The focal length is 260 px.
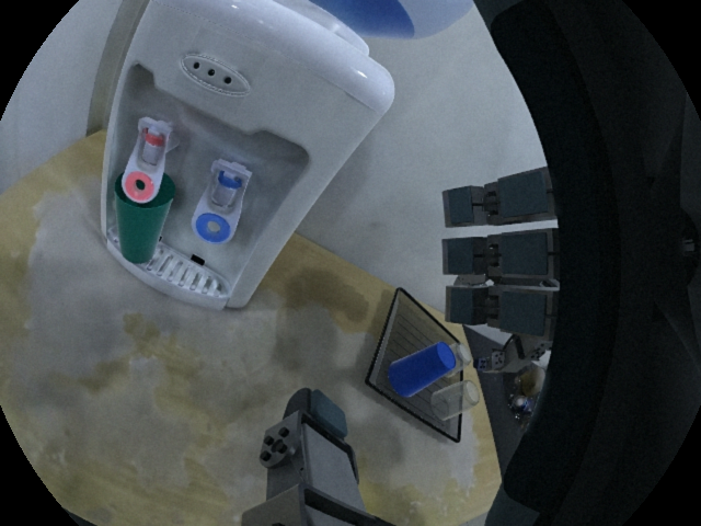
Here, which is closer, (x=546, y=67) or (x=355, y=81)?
(x=546, y=67)

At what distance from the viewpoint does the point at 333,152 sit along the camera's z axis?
0.220m

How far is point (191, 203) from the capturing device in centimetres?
29.3

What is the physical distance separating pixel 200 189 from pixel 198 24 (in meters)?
0.203

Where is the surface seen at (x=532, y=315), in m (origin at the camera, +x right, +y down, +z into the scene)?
(0.096, 0.027, 0.112)

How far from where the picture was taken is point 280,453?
0.221 ft

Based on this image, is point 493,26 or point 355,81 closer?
point 493,26

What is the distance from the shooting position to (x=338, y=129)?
0.662 ft

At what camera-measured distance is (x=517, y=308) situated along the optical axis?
0.122m

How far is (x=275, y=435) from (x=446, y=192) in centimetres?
16.5

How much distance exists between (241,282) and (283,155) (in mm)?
176

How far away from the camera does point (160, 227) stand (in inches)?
10.22

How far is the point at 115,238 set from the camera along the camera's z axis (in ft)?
0.872

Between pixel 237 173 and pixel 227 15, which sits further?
pixel 237 173

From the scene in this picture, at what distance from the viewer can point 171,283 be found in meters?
0.295

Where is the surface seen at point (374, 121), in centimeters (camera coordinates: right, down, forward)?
(2.1, -12.7, 20.9)

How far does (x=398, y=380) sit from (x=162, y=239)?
1.511ft
